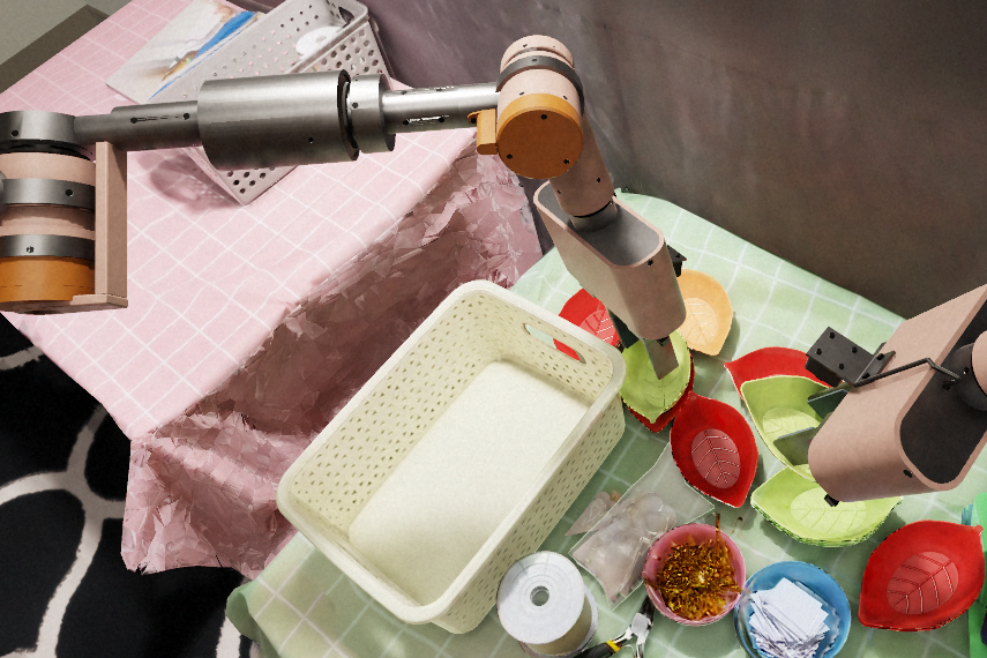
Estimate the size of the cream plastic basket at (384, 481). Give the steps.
Actual span ≈ 27.7 cm
Edge pixels: (354, 582), (564, 319)
Span in the image = √((564 − 354)² + (582 − 319)²) = 337 px
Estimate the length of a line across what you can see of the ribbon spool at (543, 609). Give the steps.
Actual span ≈ 6.9 cm
Edge pixels: (508, 633), (583, 583)
Span in the image = √((583 − 508)² + (633 − 583)²) = 90 px
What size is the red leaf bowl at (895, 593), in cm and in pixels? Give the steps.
Actual span ≈ 8.2 cm
Edge pixels: (918, 628), (929, 519)
Span in the image = √((929 − 918)² + (628 − 519)²) = 110 px
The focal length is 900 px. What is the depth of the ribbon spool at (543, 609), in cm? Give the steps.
Depth = focal length × actual span / span in the image = 900 × 6.9 / 90 = 69.0 cm
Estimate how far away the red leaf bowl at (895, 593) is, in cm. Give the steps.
Depth = focal length × actual span / span in the image = 900 × 8.2 / 110 = 67.1 cm
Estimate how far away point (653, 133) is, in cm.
91.0
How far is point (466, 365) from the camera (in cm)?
89.7
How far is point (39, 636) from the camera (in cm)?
128.5
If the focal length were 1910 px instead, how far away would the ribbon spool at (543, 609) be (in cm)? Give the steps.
Depth = focal length × actual span / span in the image = 1910 × 6.9 / 90 = 146.4 cm
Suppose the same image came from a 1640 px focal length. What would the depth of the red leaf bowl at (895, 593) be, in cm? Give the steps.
Depth = focal length × actual span / span in the image = 1640 × 8.2 / 110 = 122.3 cm
